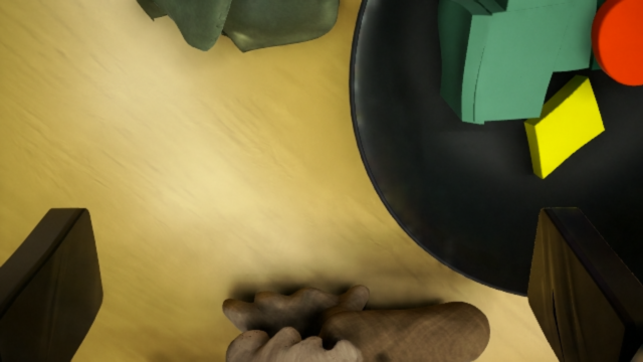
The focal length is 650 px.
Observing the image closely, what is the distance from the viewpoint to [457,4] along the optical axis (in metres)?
0.236

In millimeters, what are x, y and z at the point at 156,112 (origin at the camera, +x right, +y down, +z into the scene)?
(-71, -30, 278)

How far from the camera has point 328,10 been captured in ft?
0.823

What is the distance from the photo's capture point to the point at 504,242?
25.9 centimetres

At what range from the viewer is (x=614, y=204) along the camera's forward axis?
26.9cm

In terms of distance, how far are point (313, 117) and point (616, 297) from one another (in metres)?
0.197

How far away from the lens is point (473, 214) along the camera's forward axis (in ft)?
0.864

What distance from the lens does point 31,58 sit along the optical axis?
0.267 m

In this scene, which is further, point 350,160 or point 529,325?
point 529,325

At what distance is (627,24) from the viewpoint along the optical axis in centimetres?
21.9

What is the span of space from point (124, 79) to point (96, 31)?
0.072 feet

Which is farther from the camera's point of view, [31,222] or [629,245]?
[31,222]

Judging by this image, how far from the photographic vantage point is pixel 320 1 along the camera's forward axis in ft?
0.814

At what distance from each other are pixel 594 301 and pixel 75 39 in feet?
0.759

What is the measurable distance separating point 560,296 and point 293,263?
20.9 centimetres

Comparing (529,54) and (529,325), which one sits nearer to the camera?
(529,54)

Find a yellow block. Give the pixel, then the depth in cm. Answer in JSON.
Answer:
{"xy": [551, 134], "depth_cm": 26.0}

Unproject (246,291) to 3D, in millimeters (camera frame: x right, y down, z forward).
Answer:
(-37, 54, 317)
